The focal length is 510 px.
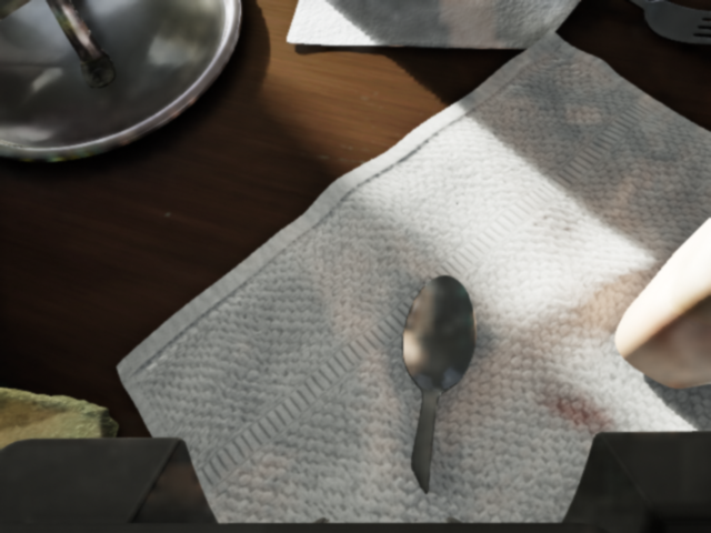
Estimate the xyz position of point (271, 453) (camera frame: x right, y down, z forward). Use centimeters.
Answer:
(-3.4, 7.6, 20.5)

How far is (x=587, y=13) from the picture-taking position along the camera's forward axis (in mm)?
296

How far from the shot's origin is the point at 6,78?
302mm

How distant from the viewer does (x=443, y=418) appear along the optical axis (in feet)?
0.673

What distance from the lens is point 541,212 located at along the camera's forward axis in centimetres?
23.4

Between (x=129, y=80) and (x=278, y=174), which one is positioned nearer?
(x=278, y=174)

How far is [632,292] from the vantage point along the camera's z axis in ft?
0.713

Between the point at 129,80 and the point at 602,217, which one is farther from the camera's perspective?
the point at 129,80

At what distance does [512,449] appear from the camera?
0.198 meters

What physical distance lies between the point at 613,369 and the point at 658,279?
0.045 metres

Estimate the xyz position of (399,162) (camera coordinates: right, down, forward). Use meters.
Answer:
(0.022, -0.053, 0.258)

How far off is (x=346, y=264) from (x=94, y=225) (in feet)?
0.442

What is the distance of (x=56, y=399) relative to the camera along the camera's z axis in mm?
210

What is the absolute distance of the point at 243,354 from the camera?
8.73 inches

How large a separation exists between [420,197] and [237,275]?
0.096 m

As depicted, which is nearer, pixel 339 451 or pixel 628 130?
pixel 339 451

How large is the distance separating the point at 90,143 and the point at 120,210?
44mm
